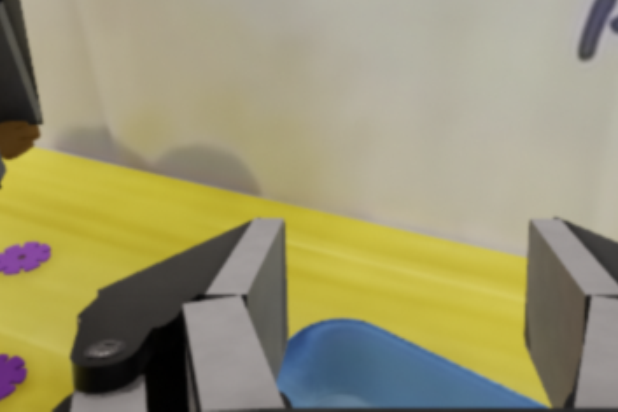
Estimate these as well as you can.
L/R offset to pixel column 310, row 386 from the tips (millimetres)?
38 mm left

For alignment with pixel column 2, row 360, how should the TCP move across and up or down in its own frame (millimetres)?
193 mm left, 113 mm down

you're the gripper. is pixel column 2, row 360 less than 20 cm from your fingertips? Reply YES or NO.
NO

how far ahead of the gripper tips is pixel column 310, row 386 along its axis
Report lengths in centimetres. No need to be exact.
14 cm

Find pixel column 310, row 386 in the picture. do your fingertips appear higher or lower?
higher

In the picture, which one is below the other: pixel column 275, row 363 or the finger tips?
pixel column 275, row 363

